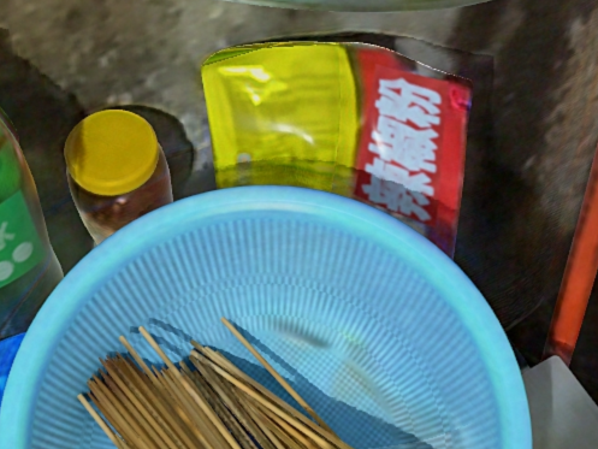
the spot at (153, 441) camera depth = 32.0 inches.
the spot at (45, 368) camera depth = 30.9 inches.
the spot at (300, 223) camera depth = 32.7 inches.
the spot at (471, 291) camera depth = 31.1 inches.
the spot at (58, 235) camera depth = 39.4 inches.
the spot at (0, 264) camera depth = 31.1 inches.
